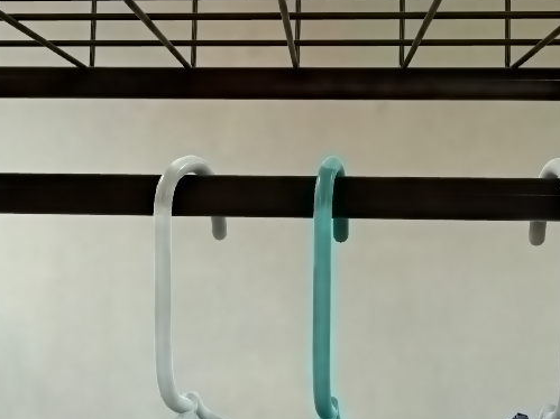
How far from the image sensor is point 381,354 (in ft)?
6.752

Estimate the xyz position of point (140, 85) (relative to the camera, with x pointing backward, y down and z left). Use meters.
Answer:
(-0.458, -0.064, 0.072)

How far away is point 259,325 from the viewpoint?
207.8cm

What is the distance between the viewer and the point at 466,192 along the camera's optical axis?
344 mm

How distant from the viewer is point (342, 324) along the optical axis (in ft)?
6.777

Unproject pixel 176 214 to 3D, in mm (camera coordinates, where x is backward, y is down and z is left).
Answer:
(-354, 2, 42)

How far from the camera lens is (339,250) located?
2071mm

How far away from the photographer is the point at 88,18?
35.9 centimetres

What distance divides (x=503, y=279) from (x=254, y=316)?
582 mm

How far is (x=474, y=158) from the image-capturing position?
2.059 m

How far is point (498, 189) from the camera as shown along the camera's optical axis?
344mm

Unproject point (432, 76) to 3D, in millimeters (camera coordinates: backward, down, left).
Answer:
(-450, -66, -76)

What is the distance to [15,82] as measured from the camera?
1.510 feet

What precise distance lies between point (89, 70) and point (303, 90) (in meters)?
0.112
